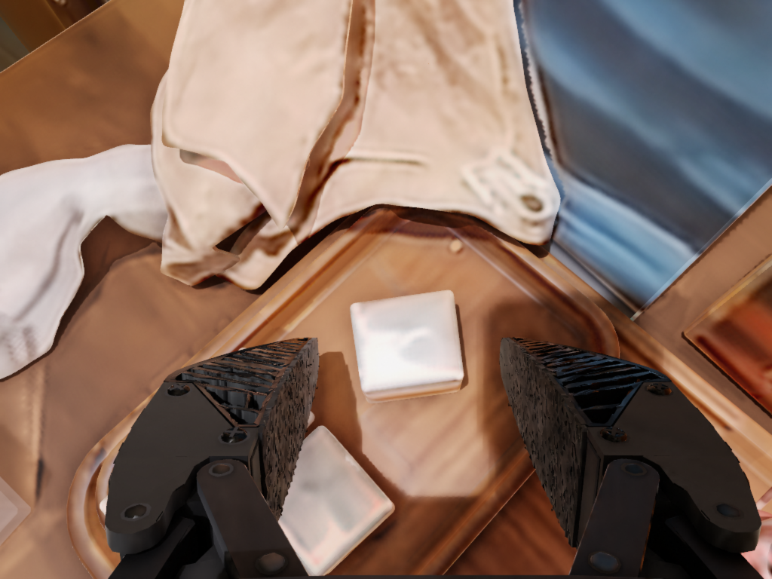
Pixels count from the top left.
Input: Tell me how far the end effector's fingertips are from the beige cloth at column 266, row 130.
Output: ~7.9 centimetres
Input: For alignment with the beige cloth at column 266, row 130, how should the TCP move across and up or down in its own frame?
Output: left by 4.3 centimetres, then up by 6.3 centimetres
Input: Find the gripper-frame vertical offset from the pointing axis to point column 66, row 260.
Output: up by 1.7 centimetres
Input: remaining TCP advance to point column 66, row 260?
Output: ~4.0 centimetres
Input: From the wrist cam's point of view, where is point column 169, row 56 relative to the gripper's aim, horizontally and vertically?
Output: left by 10.0 centimetres, then up by 8.9 centimetres
